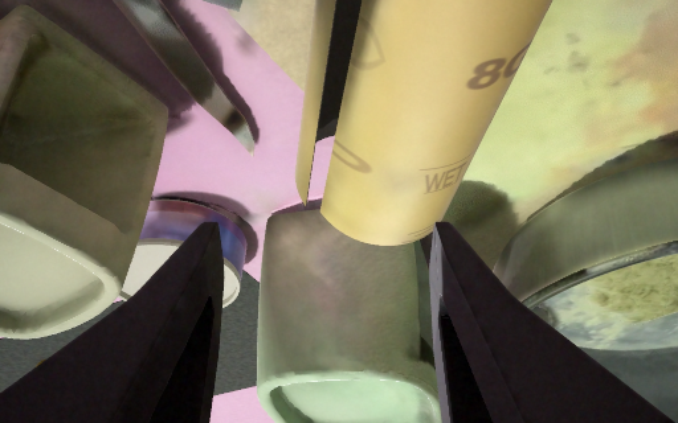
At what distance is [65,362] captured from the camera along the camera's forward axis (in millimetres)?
99

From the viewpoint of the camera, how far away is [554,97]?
12.98 inches

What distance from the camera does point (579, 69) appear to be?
1.039ft

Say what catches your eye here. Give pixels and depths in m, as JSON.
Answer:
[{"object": "kitchen knife", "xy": [199, 79], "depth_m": 0.321}]

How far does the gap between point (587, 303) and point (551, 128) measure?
0.153 metres

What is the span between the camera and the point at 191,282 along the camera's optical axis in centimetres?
12.4

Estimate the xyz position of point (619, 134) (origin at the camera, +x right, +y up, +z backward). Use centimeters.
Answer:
(12.5, 3.5, -34.7)

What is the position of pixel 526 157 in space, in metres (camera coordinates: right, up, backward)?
(0.087, 0.025, -0.361)

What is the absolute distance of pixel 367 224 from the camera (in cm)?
30.3

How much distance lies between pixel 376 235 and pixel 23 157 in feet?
0.521

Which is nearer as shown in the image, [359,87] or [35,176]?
[359,87]

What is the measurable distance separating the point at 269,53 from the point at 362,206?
75 millimetres

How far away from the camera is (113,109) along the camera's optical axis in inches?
12.80

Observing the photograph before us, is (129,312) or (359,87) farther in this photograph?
(359,87)

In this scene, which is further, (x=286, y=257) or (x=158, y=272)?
(x=286, y=257)

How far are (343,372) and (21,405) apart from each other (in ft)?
0.830

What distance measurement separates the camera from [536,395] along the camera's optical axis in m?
0.092

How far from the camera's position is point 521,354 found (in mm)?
101
